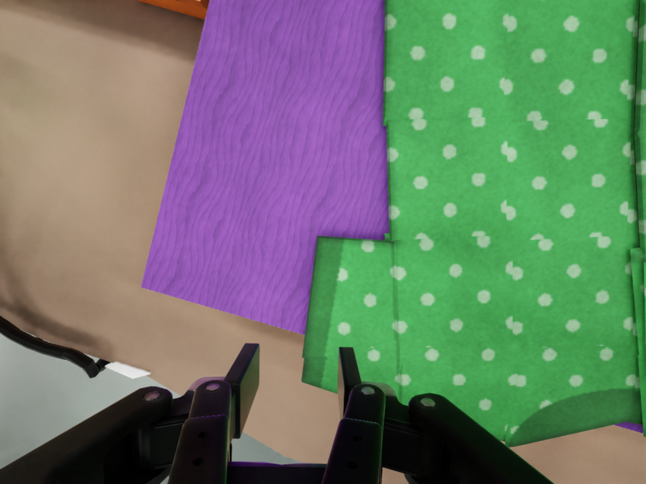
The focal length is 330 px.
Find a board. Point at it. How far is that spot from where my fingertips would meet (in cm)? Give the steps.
Where the fingertips would meet: pixel (298, 365), depth ≈ 16.0 cm
Board: pixel (322, 133), depth ≈ 21.0 cm
Forward = object depth - fingertip depth = 21.0 - 16.0 = 5.0 cm
Right of the fingertips ≈ 1.1 cm
Down from the fingertips ≈ -12.9 cm
Straight-line distance = √(forward² + right² + down²) = √(5.0² + 1.1² + (-12.9)²) = 13.9 cm
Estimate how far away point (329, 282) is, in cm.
21.4
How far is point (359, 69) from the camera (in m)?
0.205
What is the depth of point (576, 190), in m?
0.205
